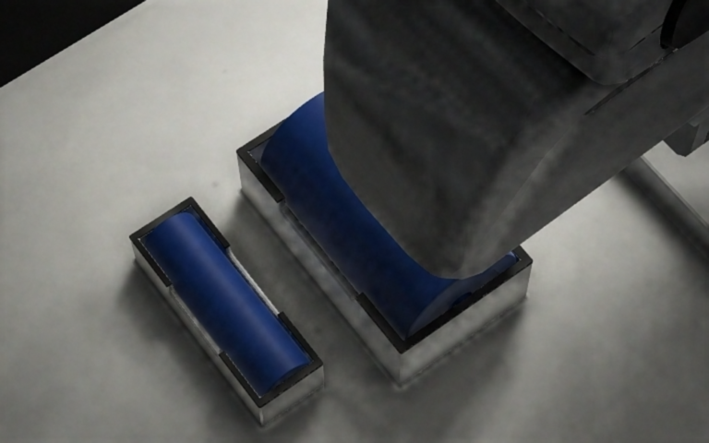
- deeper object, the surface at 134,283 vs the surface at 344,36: the surface at 134,283
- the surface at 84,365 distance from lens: 16.0in
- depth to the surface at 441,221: 11.4in
